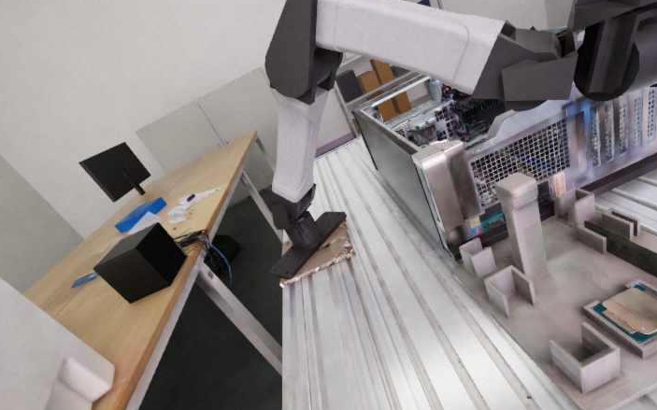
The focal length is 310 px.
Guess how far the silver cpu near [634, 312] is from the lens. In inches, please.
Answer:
11.0 inches
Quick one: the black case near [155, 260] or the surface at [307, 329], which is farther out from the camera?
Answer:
the black case near [155, 260]
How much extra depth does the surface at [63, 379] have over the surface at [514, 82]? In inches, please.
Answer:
13.8 inches
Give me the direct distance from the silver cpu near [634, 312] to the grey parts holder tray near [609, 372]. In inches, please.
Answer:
2.7 inches
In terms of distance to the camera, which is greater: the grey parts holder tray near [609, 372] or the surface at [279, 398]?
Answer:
the surface at [279, 398]
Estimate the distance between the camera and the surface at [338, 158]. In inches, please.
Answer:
43.6 inches
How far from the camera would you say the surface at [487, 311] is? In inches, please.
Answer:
14.5 inches
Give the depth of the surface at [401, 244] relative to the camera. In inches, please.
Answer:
21.6 inches
